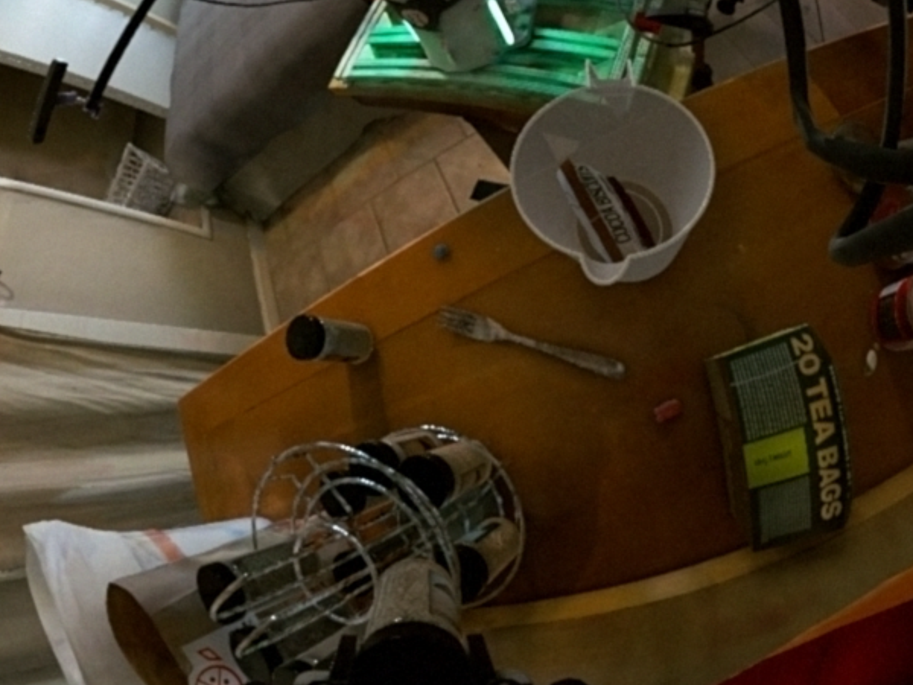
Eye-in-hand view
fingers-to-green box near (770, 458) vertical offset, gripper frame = 6.5 cm up
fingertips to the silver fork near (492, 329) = 29.0 cm
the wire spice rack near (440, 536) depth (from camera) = 21.4 cm
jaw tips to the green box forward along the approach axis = 3.7 cm
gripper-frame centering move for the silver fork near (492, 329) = 7.4 cm right, then 17.8 cm up
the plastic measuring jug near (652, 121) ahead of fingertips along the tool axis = 4.9 cm
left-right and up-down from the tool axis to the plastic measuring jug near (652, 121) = 17.1 cm right, then 30.0 cm up
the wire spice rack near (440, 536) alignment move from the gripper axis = 1.5 cm right, then 3.5 cm up
